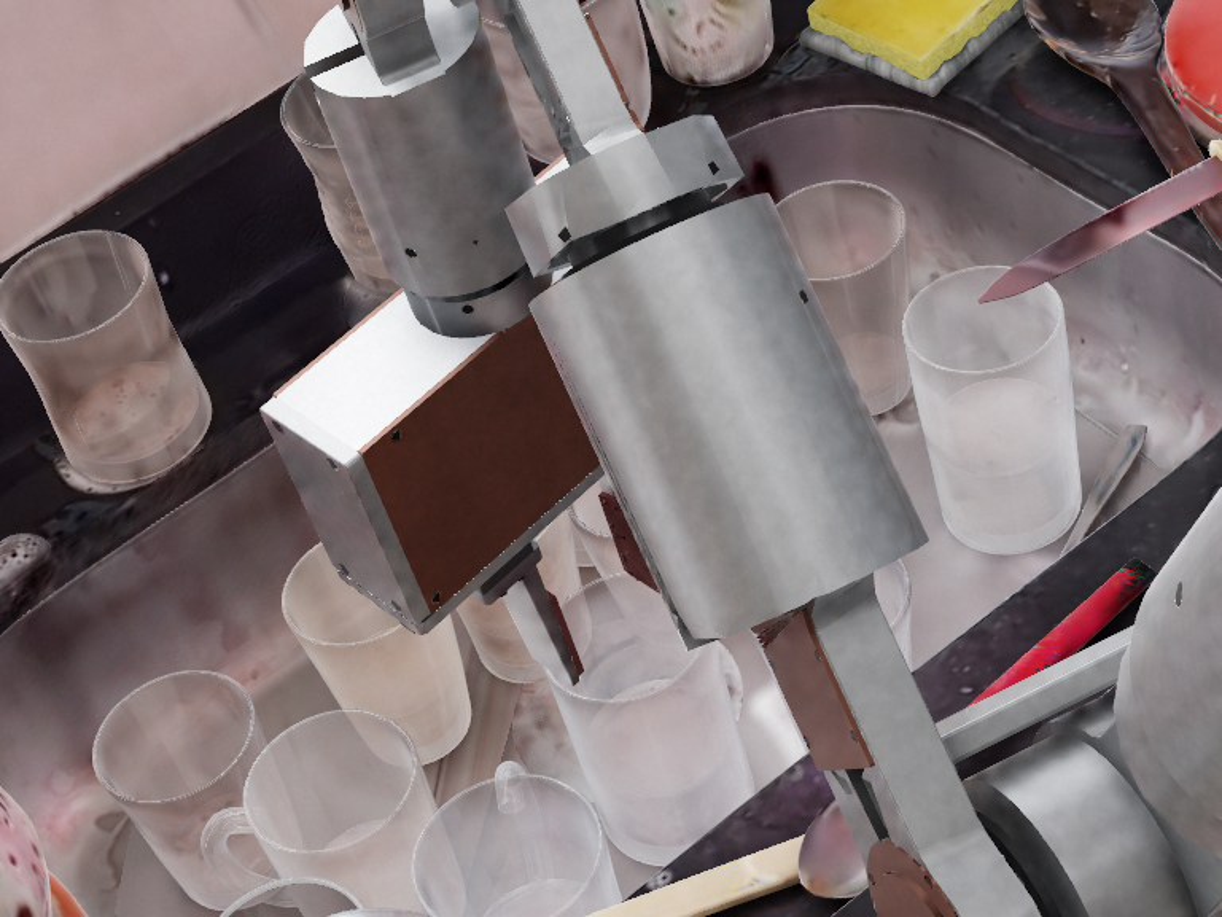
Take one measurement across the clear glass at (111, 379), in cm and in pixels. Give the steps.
True span ≈ 11.6 cm
Edges: (50, 240), (154, 475)
Span in the image = √((154 - 50)² + (475 - 240)²) = 257 px
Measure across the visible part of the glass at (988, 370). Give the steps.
True span ≈ 13.5 cm
Edges: (976, 266), (1011, 553)
Span in the image = √((1011 - 976)² + (553 - 266)²) = 289 px
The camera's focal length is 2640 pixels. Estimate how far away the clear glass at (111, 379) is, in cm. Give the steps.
Depth = focal length · true span / span in the image = 2640 · 11.6 / 257 = 119.2 cm
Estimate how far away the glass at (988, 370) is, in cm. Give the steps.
Depth = focal length · true span / span in the image = 2640 · 13.5 / 289 = 123.3 cm
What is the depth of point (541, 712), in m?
1.216
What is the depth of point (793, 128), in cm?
132.9
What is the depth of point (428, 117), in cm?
74.0
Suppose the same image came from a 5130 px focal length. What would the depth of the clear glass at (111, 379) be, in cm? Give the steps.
Depth = focal length · true span / span in the image = 5130 · 11.6 / 257 = 231.5 cm
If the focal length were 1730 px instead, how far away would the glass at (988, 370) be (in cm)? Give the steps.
Depth = focal length · true span / span in the image = 1730 · 13.5 / 289 = 80.8 cm
